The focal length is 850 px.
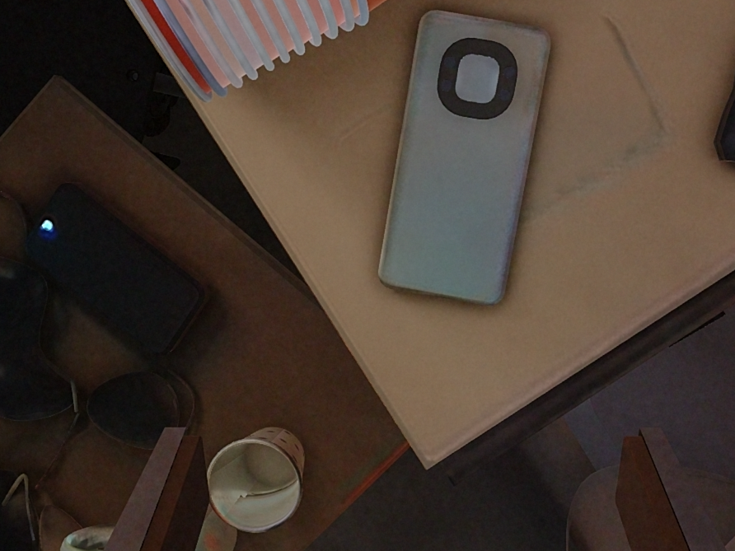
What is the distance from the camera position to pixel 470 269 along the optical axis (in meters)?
0.495

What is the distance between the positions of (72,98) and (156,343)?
212 mm

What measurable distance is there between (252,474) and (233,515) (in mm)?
61

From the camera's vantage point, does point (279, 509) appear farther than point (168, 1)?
Yes

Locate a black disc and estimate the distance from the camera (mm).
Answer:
(129,418), 715 mm

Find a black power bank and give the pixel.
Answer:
(75, 214)

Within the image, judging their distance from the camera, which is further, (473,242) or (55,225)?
(55,225)

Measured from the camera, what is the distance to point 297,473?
25.76 inches

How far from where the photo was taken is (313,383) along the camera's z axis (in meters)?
0.722

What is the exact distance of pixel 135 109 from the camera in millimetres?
846

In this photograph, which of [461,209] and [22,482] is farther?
[22,482]

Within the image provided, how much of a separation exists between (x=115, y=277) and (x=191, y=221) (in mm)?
75

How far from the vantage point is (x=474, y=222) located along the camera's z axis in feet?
1.613

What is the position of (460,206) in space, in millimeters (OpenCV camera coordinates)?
(54, -40, 491)

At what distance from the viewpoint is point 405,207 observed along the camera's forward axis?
49.3 cm

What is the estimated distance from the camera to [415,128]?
19.16 inches

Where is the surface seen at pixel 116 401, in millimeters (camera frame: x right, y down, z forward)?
(-207, 104, 715)

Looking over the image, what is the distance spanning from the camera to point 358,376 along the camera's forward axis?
71.8 cm

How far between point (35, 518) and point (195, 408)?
0.168 metres
